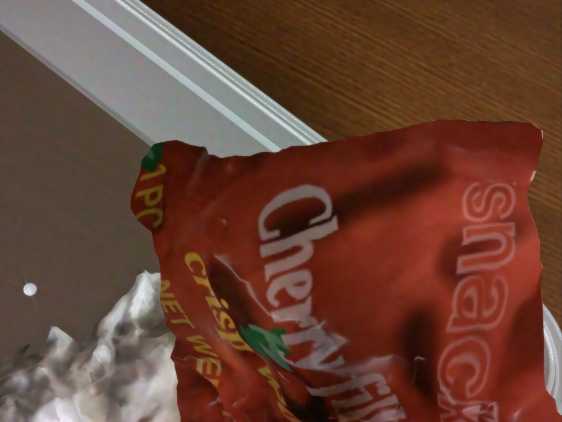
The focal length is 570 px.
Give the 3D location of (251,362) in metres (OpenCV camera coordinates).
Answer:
(-0.004, 0.020, 0.075)

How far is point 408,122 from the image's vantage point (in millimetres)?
263

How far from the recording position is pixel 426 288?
70 mm

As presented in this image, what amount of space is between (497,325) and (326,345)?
20 millimetres

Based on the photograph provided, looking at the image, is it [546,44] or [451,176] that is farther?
[546,44]

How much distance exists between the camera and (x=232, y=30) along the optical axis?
0.270 m

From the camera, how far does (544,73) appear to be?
0.892 feet

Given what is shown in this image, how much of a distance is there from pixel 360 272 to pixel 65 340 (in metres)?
0.180

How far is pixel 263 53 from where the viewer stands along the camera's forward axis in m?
0.268

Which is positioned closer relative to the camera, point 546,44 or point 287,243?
point 287,243

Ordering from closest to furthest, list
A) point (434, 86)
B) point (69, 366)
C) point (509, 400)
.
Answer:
point (509, 400), point (69, 366), point (434, 86)

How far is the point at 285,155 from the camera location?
7.3 centimetres

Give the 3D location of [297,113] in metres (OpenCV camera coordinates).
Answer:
(0.008, -0.045, 0.262)

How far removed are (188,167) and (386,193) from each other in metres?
0.027

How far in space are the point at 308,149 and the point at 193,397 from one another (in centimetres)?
4.4

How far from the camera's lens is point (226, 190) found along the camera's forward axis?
0.240 feet

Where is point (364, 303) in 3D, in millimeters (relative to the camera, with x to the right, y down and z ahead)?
(10, 11, 68)

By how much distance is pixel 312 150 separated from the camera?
7.2 cm

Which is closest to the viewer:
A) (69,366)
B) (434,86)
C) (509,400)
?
(509,400)

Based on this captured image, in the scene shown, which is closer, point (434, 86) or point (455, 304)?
point (455, 304)

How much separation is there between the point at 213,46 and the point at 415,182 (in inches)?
8.41

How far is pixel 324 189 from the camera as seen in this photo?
7.2cm
